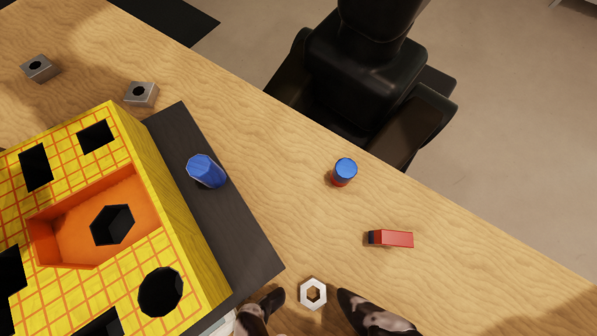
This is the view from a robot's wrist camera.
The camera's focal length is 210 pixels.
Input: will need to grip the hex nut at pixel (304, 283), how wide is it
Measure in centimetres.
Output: 2.2 cm.
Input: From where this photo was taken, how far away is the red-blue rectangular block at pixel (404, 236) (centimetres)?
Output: 16.4 cm.
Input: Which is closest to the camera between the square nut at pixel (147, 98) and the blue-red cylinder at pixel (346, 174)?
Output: The blue-red cylinder.
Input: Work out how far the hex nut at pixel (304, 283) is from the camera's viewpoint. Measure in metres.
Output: 0.170 m.
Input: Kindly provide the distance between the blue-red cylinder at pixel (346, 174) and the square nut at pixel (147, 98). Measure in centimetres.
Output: 23.3 cm.
